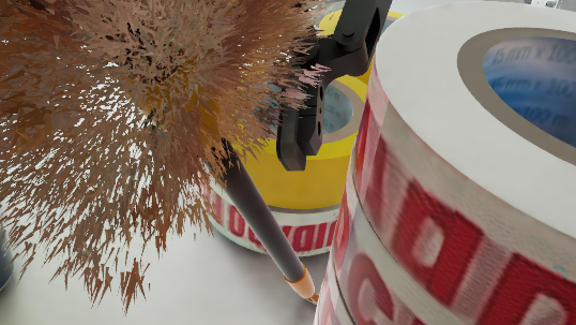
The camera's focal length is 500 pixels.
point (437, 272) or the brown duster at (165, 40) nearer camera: brown duster at (165, 40)
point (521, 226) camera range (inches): 4.1
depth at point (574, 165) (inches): 4.5
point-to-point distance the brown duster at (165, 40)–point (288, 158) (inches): 3.6
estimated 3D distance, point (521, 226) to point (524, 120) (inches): 1.5
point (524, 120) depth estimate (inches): 5.1
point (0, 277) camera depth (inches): 12.5
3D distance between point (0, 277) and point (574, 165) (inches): 12.6
